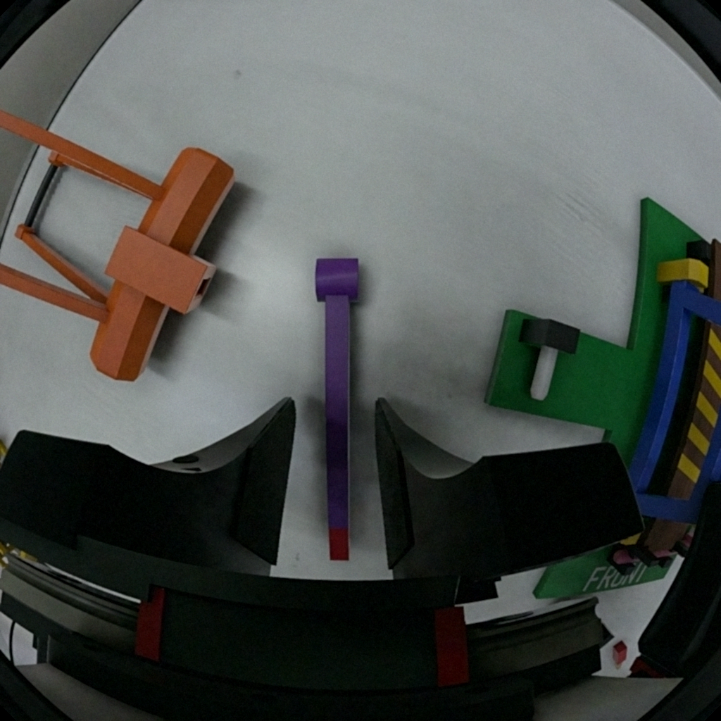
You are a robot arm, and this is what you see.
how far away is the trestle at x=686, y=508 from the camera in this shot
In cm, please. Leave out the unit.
9.9
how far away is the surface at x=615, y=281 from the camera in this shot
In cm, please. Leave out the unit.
15.9
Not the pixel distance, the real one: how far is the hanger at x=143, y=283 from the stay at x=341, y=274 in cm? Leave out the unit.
8.3
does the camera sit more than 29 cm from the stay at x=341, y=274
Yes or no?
no
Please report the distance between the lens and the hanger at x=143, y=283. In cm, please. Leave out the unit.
11.9
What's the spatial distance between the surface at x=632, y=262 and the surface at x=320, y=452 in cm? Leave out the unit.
21.5
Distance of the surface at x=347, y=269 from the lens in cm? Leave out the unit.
13.9
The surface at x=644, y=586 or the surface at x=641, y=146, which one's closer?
surface at x=641, y=146
